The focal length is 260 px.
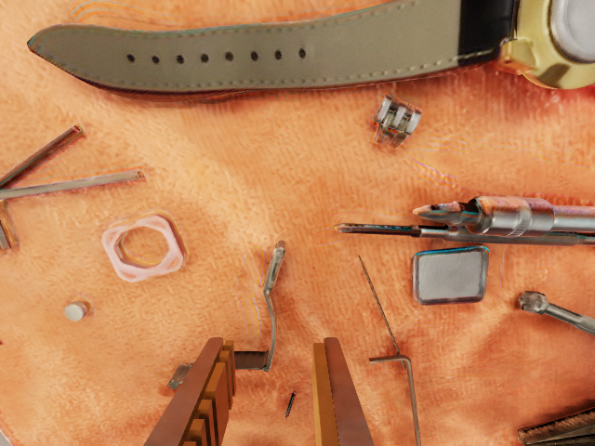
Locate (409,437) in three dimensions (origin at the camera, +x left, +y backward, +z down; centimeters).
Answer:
(-4.6, -10.5, 8.8)

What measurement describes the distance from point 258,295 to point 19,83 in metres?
0.095

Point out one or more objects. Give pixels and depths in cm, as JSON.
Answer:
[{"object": "white plastic ring", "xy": [159, 220], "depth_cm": 8.0}, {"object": "thin hex key", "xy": [410, 382], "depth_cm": 9.3}, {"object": "bracelet links", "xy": [394, 119], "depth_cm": 7.3}, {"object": "leather strap watch", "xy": [540, 41], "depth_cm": 5.5}, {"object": "thin bent strip", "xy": [280, 251], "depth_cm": 7.6}]

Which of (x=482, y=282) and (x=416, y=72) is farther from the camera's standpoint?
(x=482, y=282)

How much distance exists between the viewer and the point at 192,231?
85 mm

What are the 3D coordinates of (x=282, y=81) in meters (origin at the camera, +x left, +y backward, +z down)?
(0.004, -0.070, -0.039)

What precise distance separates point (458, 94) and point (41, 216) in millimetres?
135

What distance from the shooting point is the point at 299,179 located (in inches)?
3.16

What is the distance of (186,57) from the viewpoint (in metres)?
0.069

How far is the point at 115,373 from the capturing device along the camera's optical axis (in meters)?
0.096

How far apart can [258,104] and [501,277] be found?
0.099m

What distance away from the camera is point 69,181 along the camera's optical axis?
0.256ft

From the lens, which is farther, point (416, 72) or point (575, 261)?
point (575, 261)

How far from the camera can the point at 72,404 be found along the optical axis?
0.099m

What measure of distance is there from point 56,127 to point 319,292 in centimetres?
9.7

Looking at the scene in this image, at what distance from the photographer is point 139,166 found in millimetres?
80

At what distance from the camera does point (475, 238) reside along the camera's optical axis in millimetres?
79
